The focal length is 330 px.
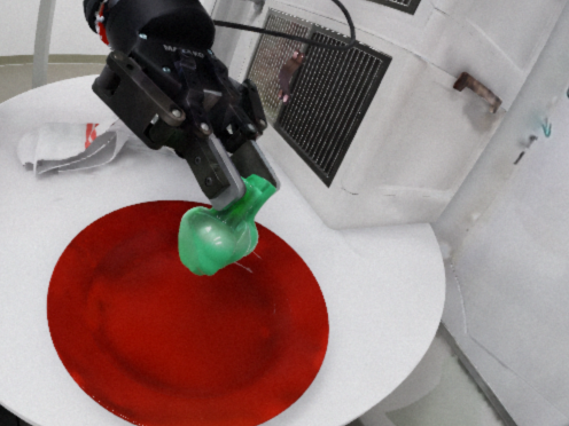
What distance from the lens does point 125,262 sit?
30.8 cm

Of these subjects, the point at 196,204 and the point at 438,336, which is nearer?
the point at 196,204

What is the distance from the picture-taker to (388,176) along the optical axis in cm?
45.8

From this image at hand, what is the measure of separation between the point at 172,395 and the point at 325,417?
131mm

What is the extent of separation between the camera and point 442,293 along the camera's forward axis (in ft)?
1.449

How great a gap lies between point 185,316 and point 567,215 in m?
0.593

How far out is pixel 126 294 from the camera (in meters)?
0.282

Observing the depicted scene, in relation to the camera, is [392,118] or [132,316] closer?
[132,316]

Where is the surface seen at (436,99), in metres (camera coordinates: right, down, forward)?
(0.198, -0.156, 0.392)

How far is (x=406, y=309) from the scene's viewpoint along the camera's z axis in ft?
1.279

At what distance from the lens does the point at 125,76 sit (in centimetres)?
14.8

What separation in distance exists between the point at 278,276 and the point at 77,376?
22.0 cm

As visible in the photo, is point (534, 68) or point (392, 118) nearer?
point (392, 118)

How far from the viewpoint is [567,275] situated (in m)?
0.412

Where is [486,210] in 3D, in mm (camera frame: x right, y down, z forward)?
(389, -13, 557)

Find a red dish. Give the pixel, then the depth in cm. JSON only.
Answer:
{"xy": [137, 296], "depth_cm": 28.5}

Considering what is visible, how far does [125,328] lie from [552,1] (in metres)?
0.734

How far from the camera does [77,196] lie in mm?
363
